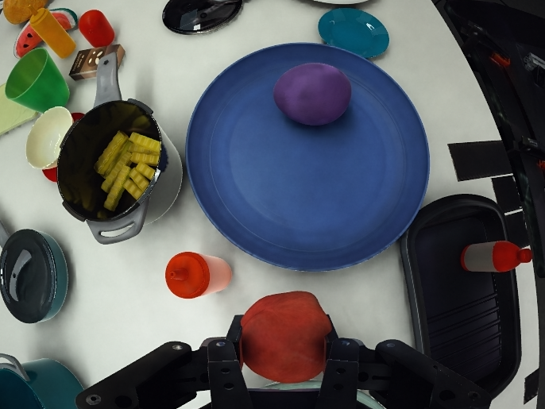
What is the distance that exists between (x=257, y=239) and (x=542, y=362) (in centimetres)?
173.3

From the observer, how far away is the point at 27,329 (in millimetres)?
275

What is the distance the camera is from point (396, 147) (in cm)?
30.9

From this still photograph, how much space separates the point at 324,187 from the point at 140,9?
0.40 meters

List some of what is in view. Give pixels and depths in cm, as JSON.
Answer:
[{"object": "red ketchup squeeze bottle", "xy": [202, 275], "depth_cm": 20.0}, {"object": "red fruit", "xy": [273, 341], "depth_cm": 12.4}, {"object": "small teal plate", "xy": [344, 22], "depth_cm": 35.3}, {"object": "purple egg-shaped toy", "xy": [298, 87], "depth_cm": 26.2}, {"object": "black pot", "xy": [160, 198], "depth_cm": 25.8}, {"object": "red rounded cylinder", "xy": [97, 22], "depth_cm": 30.4}]

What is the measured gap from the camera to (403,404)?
3.51 inches

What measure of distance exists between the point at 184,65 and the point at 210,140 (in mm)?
125

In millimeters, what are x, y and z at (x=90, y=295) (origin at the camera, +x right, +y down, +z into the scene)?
(-210, 103, 286)

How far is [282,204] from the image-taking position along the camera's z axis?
0.30 metres

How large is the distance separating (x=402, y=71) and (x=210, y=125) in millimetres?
256

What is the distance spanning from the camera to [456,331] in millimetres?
272

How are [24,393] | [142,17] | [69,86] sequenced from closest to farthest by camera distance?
[24,393] < [69,86] < [142,17]

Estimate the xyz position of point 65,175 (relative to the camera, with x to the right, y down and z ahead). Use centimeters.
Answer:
(-20.0, -2.9, 23.9)

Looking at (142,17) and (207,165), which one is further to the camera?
(142,17)

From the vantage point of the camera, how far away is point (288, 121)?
317mm

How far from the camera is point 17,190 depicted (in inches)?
12.29

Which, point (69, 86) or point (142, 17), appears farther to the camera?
point (142, 17)

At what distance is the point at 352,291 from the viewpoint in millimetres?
287
